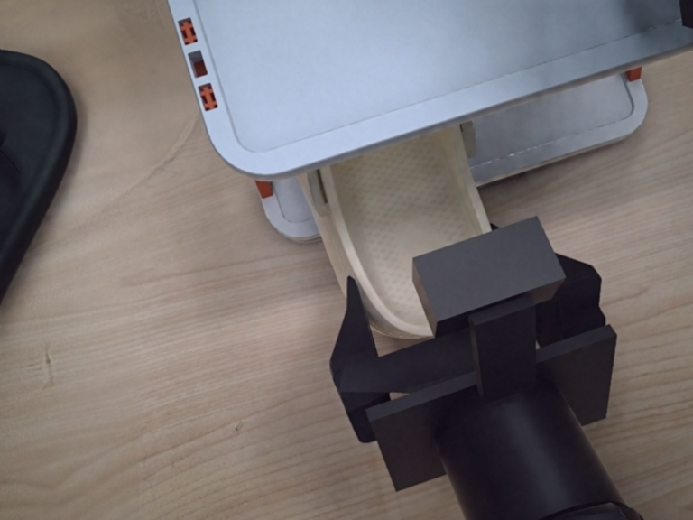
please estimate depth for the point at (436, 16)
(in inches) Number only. 9.7
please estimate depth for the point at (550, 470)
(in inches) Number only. 9.2
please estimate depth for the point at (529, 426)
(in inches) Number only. 9.7
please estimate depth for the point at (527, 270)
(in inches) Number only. 8.1
